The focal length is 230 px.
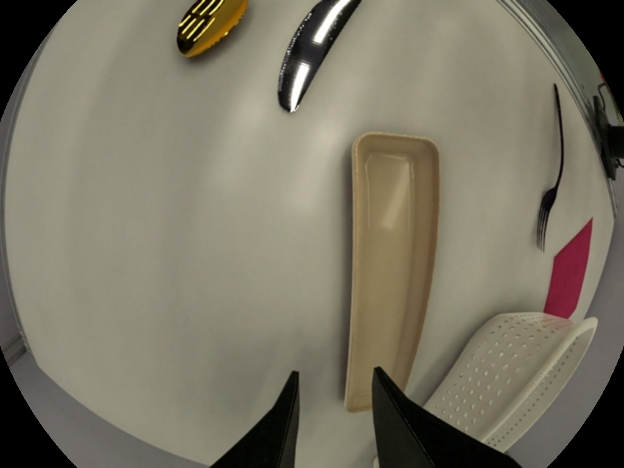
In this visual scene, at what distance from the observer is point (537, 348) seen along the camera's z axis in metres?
0.180

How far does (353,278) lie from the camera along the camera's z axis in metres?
0.119

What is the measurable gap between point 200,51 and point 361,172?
11.6 cm

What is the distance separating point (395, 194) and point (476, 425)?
18.9cm

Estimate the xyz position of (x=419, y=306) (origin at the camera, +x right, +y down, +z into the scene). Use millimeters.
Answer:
(71, 48, 133)

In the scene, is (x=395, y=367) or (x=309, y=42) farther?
(x=395, y=367)

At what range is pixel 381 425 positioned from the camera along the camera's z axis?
66mm

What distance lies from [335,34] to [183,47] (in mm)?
91

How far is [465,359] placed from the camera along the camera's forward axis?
0.499 ft

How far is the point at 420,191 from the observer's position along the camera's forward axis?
12.2 cm

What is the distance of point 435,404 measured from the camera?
15.9 cm

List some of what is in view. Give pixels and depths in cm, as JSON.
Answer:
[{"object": "silver knife", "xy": [321, 41], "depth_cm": 10.0}, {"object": "gold utensil", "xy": [203, 21], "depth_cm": 8.7}, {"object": "black fork", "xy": [546, 200], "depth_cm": 14.0}, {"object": "white plastic basket", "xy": [490, 407], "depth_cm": 9.6}, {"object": "magenta napkin", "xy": [563, 263], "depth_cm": 16.9}, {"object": "beige utensil tray", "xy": [397, 312], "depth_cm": 14.2}]

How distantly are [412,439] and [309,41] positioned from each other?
183 millimetres

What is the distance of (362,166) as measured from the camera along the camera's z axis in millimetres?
118

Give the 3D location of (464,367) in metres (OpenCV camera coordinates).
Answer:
(0.137, 0.120, 0.148)

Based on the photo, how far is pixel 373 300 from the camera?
0.137m

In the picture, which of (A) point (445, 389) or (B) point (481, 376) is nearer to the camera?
(B) point (481, 376)

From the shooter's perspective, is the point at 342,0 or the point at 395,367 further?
the point at 395,367
